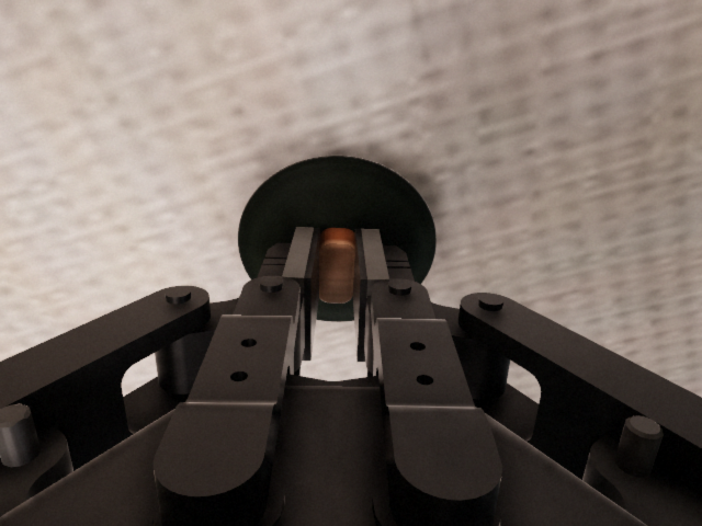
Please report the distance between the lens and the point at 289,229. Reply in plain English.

It's 16 centimetres away.

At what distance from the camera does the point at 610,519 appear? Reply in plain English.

6 centimetres or so.

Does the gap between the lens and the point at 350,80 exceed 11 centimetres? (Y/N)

Y.

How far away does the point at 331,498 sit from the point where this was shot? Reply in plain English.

Somewhere near 7 centimetres.

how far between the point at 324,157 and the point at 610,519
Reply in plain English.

Close to 11 centimetres.

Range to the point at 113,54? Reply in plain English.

Estimated at 16 centimetres.

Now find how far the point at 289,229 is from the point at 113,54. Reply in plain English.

Approximately 7 centimetres.

